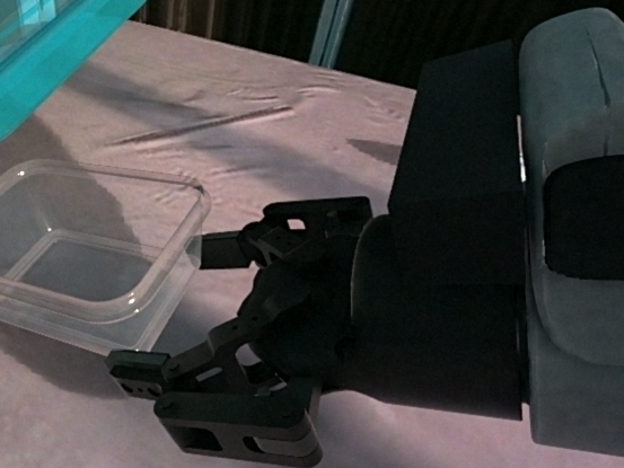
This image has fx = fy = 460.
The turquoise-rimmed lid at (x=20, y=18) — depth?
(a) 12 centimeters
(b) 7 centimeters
a

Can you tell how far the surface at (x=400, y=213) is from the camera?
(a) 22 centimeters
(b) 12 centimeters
b

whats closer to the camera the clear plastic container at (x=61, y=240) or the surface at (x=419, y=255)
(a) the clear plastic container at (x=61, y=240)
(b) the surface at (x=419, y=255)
b

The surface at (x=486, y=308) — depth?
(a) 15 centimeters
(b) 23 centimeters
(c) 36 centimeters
a

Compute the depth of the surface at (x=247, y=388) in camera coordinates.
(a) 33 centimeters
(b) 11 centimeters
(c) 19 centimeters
c

